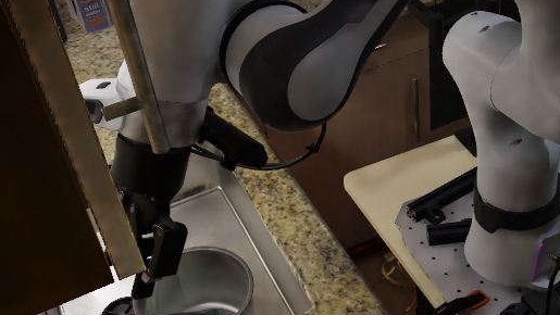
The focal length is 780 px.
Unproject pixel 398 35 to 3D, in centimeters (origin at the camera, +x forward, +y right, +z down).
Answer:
(189.7, 28.9, -29.8)

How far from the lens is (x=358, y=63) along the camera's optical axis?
683mm

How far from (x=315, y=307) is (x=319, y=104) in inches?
22.52

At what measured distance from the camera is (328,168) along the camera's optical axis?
2.052 meters

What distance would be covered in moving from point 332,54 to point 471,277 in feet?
2.240

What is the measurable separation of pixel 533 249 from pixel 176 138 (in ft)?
2.047

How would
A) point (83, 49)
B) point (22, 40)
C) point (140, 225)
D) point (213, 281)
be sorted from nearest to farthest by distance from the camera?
point (22, 40) < point (140, 225) < point (213, 281) < point (83, 49)

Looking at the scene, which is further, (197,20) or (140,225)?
(140,225)

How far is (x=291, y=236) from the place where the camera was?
129.4 centimetres

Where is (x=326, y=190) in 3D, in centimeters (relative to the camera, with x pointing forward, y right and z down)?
(209.4, 12.6, 8.9)

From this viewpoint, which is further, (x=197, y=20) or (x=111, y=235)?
(x=197, y=20)

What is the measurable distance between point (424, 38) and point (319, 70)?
1.341 m

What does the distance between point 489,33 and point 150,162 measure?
502 millimetres

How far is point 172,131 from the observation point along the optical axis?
715mm

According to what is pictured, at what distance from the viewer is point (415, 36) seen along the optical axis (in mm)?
1921

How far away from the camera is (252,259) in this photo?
1474 millimetres

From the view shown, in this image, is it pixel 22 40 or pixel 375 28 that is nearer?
pixel 22 40

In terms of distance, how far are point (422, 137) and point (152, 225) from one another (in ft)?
4.812

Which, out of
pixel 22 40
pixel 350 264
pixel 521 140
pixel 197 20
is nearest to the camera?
pixel 22 40

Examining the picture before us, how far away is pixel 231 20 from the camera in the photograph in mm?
721

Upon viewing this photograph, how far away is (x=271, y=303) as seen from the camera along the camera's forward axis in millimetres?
1383

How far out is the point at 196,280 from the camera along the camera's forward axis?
1367mm

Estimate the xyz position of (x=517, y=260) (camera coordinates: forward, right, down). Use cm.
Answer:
(113.8, 34.7, 15.0)
